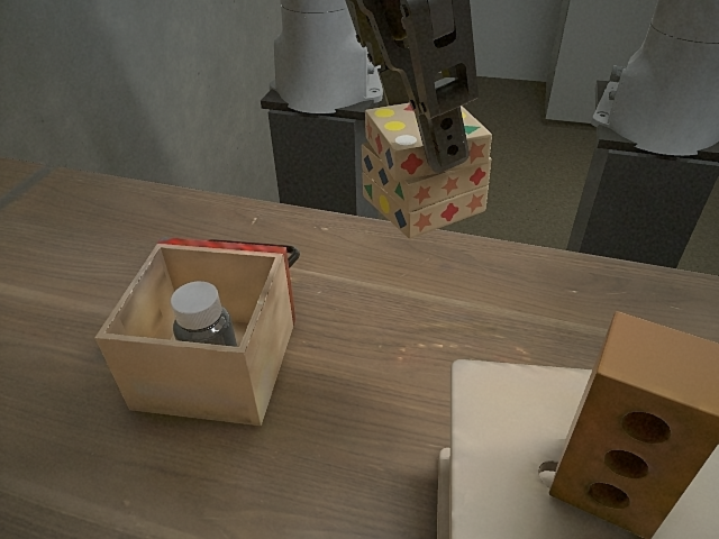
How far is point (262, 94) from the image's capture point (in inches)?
71.08

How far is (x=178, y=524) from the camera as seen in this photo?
1.312ft

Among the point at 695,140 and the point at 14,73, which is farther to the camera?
the point at 14,73

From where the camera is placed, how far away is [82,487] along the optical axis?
0.42 meters

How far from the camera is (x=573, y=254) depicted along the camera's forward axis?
24.12 inches

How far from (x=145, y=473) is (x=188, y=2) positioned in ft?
4.07

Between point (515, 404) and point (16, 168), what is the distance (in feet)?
2.41

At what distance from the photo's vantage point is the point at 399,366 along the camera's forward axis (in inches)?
19.77

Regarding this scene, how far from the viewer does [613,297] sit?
0.56 meters

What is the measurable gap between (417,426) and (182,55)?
1213 millimetres

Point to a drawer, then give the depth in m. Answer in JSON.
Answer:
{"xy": [243, 382], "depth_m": 0.423}

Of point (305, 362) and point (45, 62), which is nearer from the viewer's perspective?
point (305, 362)

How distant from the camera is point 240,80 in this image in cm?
166.1

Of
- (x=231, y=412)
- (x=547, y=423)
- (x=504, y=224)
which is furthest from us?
(x=504, y=224)

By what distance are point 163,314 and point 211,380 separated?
0.11 m

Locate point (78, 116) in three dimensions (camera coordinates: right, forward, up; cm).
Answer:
(-53.8, 109.6, 29.3)

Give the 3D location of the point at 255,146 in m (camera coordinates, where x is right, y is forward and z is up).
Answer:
(-0.331, 1.826, 0.392)

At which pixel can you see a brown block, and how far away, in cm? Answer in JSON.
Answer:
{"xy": [636, 376], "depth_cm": 22.7}

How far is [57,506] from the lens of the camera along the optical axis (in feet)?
1.35
